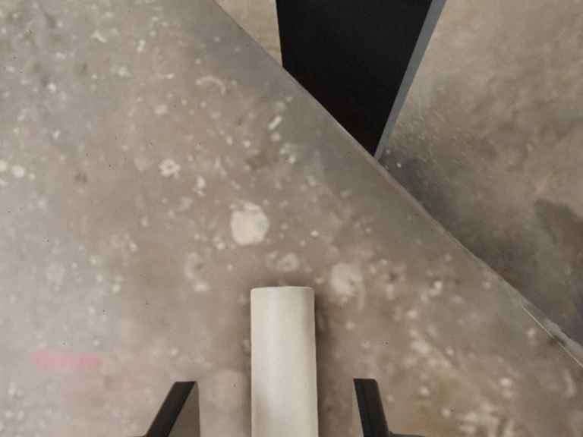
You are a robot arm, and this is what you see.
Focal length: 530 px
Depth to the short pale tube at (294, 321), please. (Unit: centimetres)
17.4
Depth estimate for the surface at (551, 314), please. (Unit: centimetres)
93.4
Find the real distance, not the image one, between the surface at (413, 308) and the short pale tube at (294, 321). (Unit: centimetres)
4.9
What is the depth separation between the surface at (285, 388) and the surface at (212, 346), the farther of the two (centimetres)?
2.6
